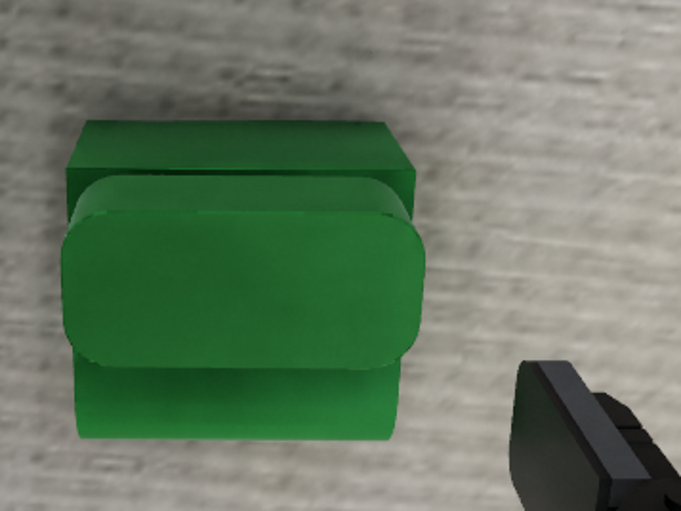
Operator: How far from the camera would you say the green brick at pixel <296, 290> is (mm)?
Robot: Roughly 182 millimetres from the viewpoint.
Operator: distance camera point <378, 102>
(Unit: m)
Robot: Estimated at 0.231 metres.
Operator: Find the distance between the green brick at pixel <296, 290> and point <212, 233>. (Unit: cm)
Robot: roughly 1.7 centimetres
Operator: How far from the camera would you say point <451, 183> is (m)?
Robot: Looks like 0.240 metres.
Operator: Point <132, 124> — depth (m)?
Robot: Estimated at 0.222 metres.
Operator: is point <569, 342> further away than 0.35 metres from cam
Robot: no
